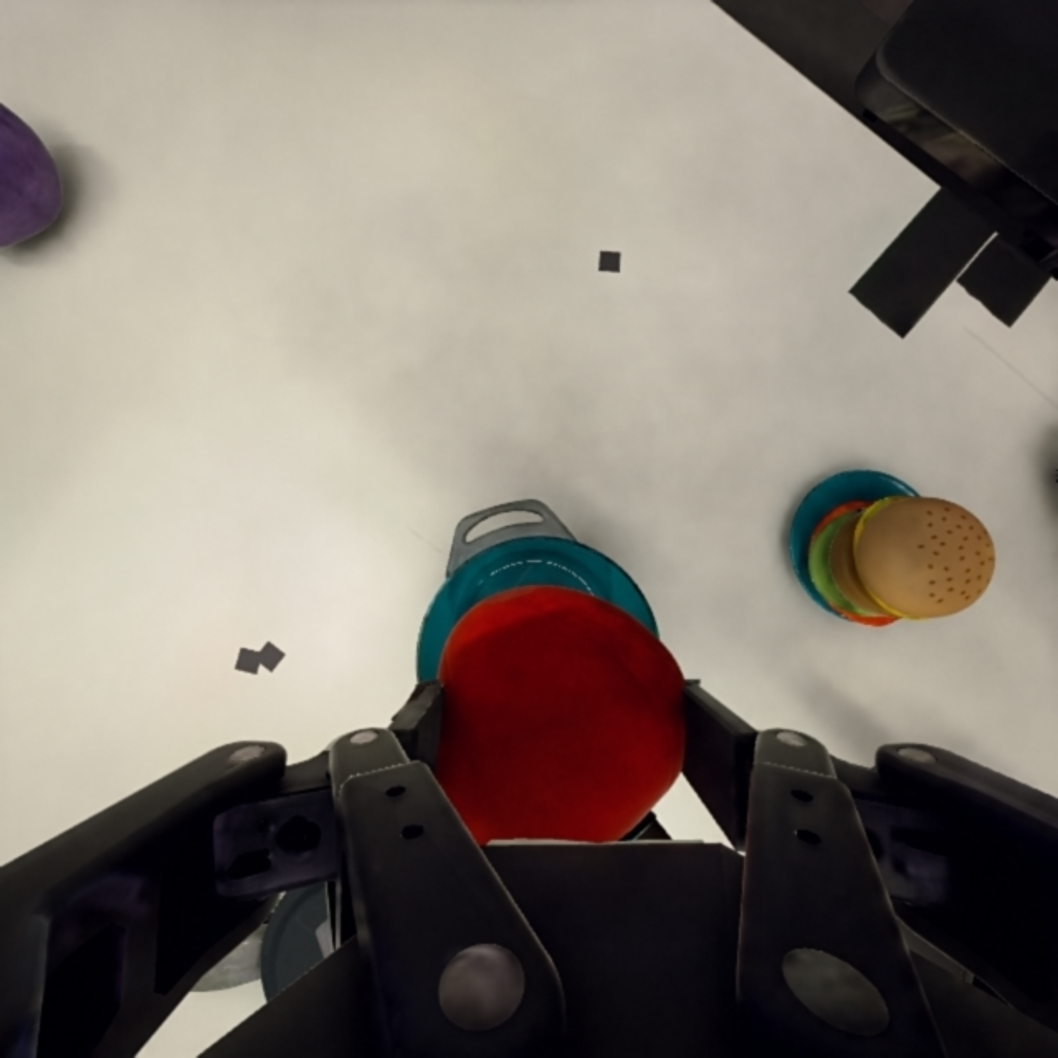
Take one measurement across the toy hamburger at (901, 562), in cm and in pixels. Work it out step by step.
True size: about 6.9 cm
Edges: (894, 496), (908, 617)
Apparent size = sqrt((908 - 894)^2 + (617 - 496)^2) = 122 px
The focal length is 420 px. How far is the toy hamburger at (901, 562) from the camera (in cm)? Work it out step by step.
Distance from the camera = focal length * true size / apparent size = 420 * 6.9 / 122 = 23.8 cm
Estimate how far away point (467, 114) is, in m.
0.298
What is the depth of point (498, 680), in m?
0.105
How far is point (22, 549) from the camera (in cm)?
27.5
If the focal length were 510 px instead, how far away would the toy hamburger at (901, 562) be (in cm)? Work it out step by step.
Distance from the camera = focal length * true size / apparent size = 510 * 6.9 / 122 = 28.8 cm
